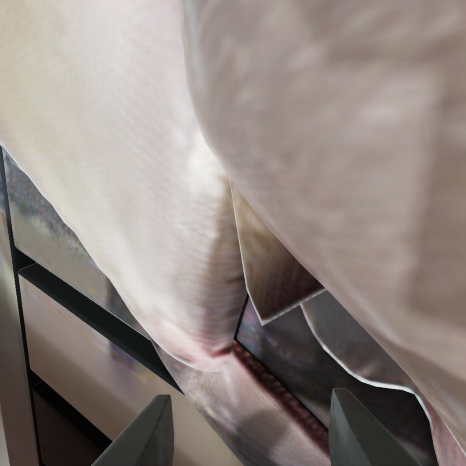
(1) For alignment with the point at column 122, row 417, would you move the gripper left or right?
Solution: Left.
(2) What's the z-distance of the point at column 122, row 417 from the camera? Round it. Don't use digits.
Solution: Ten inches.
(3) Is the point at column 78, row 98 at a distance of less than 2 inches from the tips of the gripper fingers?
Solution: No.
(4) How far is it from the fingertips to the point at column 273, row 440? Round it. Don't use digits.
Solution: Three inches.
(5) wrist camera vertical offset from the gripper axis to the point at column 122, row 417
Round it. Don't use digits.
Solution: Down five inches.
